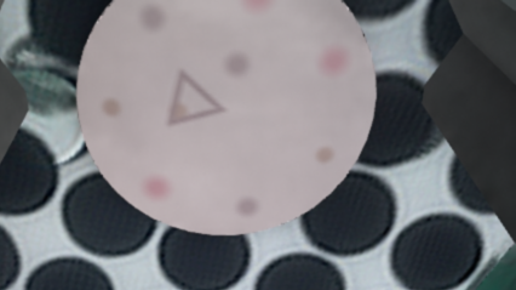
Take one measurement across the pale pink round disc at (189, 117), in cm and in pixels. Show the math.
Physical size ≈ 5.0 cm
Edges: (77, 117), (372, 117)
Size in pixels = 372 - 77 = 295 px
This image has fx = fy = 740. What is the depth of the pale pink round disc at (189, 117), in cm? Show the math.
Distance from the camera = focal length * physical size / size in pixels = 740 * 5.0 / 295 = 12.5 cm
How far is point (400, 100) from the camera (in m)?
0.128
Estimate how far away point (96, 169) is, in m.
0.134
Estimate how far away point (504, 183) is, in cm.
8.1
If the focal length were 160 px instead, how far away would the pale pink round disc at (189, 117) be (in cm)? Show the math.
Distance from the camera = focal length * physical size / size in pixels = 160 * 5.0 / 295 = 2.7 cm
